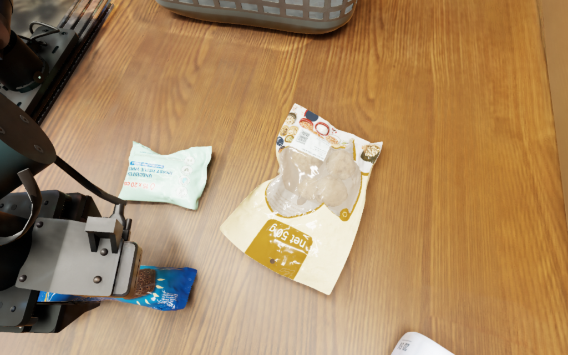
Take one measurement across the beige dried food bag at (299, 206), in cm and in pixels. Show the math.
Actual span ≈ 21.1 cm
Opposite edges: (271, 270), (334, 127)
Apparent span = sqrt((334 - 271)^2 + (270 - 127)^2) = 156 px
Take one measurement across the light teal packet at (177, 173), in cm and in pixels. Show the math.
Actual span ≈ 10.6 cm
Opposite edges: (128, 167), (206, 178)
Apparent span = sqrt((206 - 128)^2 + (178 - 167)^2) = 79 px
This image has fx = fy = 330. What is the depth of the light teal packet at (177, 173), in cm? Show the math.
Distance from the camera = focal length * actual span / apparent span = 330 * 10.6 / 79 = 44.3 cm
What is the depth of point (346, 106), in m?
0.50
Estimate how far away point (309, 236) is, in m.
0.39
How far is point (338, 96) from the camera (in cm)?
50.6
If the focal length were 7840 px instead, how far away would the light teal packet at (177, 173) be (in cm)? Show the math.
Distance from the camera = focal length * actual span / apparent span = 7840 * 10.6 / 79 = 1051.9 cm
